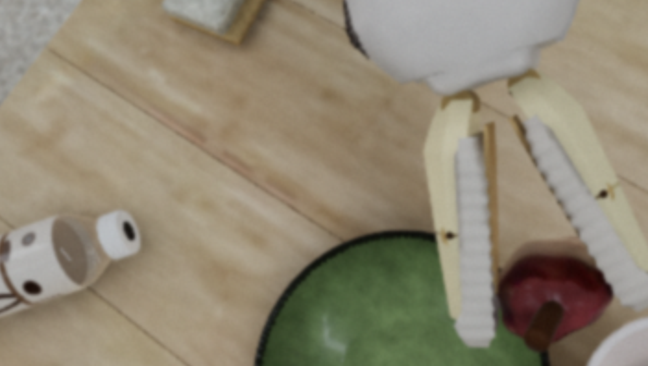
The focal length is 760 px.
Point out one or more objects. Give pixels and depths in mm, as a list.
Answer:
- small kitchen sponge (215, 2): 675 mm
- white plastic bottle (61, 270): 609 mm
- dark red pepper (532, 300): 287 mm

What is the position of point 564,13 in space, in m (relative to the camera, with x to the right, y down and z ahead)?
(0.087, -0.061, 0.273)

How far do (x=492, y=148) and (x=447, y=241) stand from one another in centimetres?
4.1

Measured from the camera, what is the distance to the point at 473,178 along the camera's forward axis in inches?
11.04

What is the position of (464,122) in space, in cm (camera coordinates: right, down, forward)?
(5.3, -2.2, 28.3)

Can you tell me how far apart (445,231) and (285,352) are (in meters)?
0.294

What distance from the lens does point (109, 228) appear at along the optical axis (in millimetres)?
614

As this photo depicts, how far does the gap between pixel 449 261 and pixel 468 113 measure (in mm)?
59

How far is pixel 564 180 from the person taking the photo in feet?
0.898

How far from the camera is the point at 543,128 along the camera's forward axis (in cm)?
27.2

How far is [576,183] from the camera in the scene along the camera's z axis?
273 millimetres

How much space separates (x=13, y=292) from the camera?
619mm

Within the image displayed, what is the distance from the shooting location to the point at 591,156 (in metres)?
0.275

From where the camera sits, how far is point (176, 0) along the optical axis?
27.06 inches
